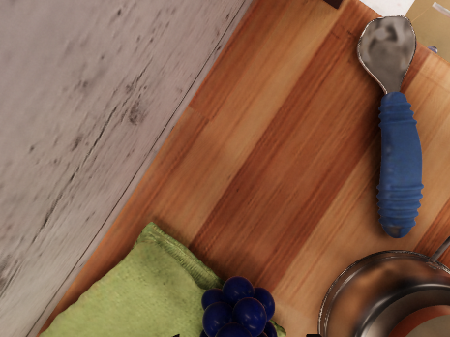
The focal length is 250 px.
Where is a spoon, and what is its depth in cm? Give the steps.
Location: (375, 46)
Edge pixels: (385, 16), (396, 238)
Size in the image = √((396 − 385)² + (238 − 16)²) = 222 px
Actual size ≈ 13.0 cm
Depth = focal length × actual size / size in the image = 250 × 13.0 / 222 = 14.6 cm
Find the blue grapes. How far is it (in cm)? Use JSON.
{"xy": [225, 336], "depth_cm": 11.3}
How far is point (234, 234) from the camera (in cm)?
15.6
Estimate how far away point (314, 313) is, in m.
0.16
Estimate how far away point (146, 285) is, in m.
0.14
